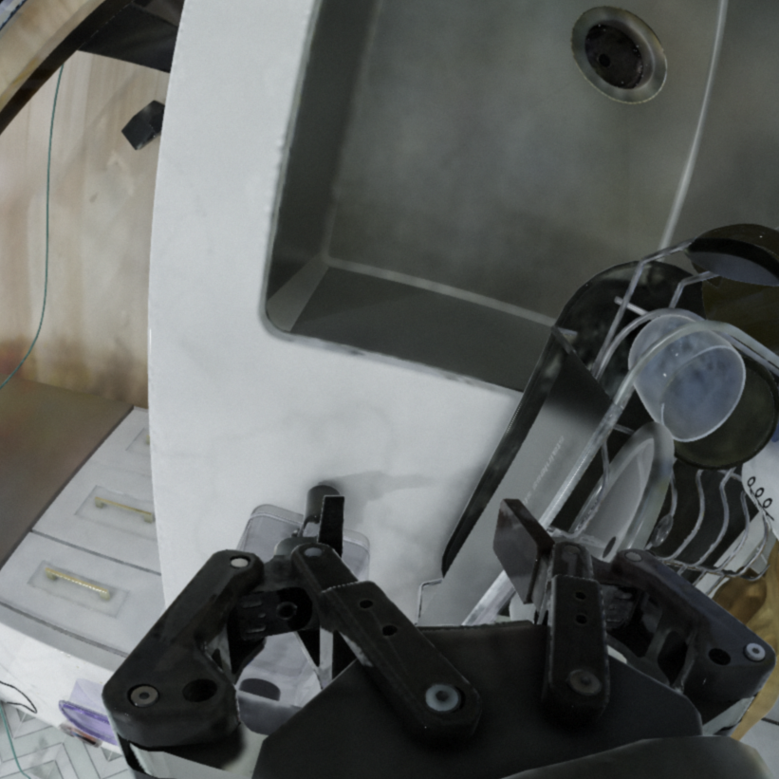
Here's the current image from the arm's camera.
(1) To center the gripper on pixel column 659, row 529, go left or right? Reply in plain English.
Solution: Aligning the TCP with pixel column 659, row 529 requires a shift to the right.
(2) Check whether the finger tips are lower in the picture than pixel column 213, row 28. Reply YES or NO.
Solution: YES.
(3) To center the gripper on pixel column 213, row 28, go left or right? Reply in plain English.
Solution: Aligning the TCP with pixel column 213, row 28 requires a shift to the left.
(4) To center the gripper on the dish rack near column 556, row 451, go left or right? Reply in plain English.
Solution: Aligning the TCP with the dish rack near column 556, row 451 requires a shift to the right.
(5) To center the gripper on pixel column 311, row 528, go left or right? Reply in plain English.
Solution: Aligning the TCP with pixel column 311, row 528 requires a shift to the left.
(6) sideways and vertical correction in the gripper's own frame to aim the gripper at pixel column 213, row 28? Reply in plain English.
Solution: To center pixel column 213, row 28 on the tool axis, the gripper moves 4.2 inches to the left and 10.2 inches up.
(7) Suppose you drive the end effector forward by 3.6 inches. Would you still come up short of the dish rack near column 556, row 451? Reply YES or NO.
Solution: NO
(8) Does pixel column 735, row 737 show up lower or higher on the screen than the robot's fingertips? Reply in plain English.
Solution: Pixel column 735, row 737 is lower in the image.
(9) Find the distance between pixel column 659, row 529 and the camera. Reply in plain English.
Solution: Looking through the camera, pixel column 659, row 529 is about 7.3 inches away.
